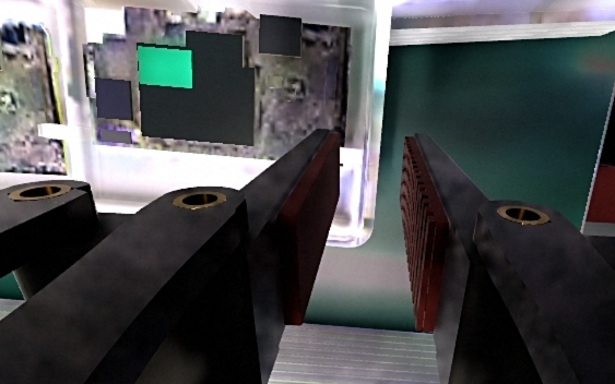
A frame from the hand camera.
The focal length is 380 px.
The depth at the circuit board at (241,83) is 0.15 m.
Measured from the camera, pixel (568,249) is 0.03 m away.
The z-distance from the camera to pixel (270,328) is 0.06 m.
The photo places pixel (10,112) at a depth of 0.17 m.
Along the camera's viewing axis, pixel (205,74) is 0.15 m out.
